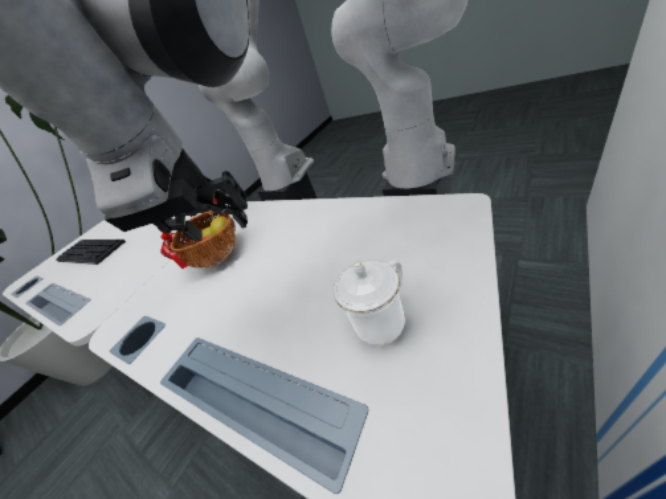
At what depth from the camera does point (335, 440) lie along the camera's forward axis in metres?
0.330

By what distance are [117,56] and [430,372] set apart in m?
0.485

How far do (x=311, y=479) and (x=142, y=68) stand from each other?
469 mm

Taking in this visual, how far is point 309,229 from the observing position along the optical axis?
0.713m

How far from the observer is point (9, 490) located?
1.253m

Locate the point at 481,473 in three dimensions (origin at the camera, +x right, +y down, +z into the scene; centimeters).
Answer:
(14.8, 22.6, 27.1)

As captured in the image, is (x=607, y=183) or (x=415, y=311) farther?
(x=607, y=183)

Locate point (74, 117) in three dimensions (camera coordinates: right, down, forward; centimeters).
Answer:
(-22.1, -11.2, 23.7)

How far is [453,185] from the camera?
195.8cm

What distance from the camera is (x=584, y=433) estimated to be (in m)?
0.811

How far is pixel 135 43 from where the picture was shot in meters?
0.236

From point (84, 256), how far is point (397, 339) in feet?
4.087

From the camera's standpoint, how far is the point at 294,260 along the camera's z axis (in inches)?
25.03

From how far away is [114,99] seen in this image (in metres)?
0.249

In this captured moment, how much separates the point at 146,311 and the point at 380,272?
623 millimetres

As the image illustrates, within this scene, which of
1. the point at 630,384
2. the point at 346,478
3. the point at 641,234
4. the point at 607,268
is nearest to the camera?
the point at 346,478

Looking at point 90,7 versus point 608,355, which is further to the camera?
point 608,355
